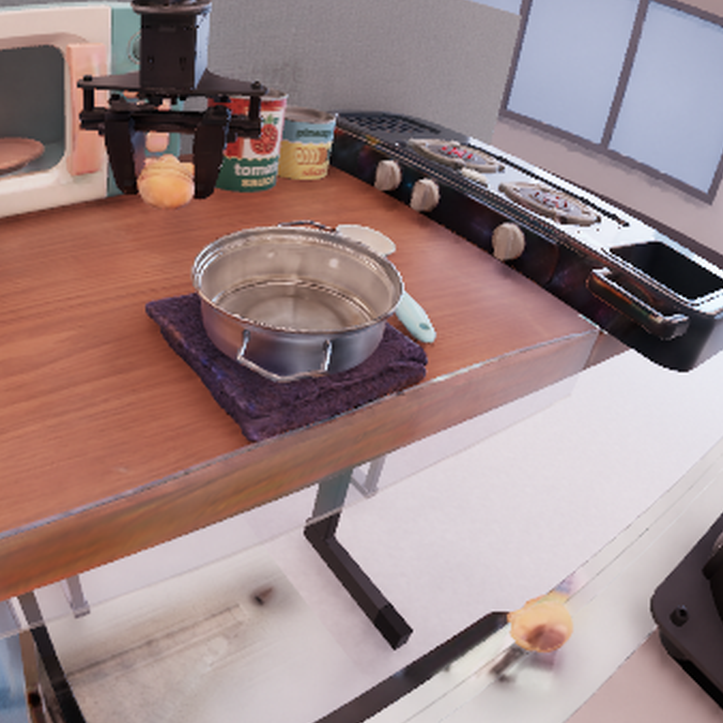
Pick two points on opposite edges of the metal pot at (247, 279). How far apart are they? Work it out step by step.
Real size ≈ 9.6 cm
Edges: (203, 318), (401, 280)
Size in the image = √((401 - 203)² + (318 - 280)²) = 202 px
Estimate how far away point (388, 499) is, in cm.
123.5
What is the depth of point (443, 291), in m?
0.39
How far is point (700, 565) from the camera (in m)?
0.20
